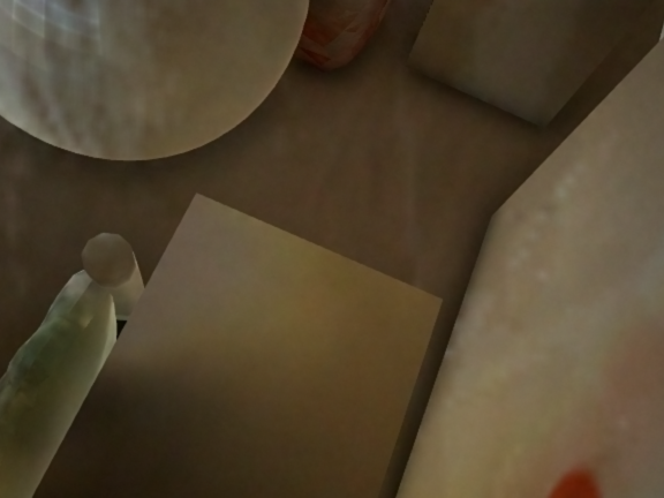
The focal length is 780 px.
distance from camera to the spot at (82, 210)? (in centimeters) -> 22.2 cm.
how much farther is the spot at (449, 241) compared to the spot at (564, 338)
(in centimeters) -> 10.4 cm.
Looking at this photo, what's the depth of the spot at (560, 435)? (in centimeters) -> 11.7 cm.
What depth would a depth sensor at the camera report for the spot at (476, 233)? (in centimeters) -> 23.8 cm.
Based on this photo, what's the distance between the spot at (449, 241) and the spot at (560, 435)? (in centimeters) -> 12.3 cm.
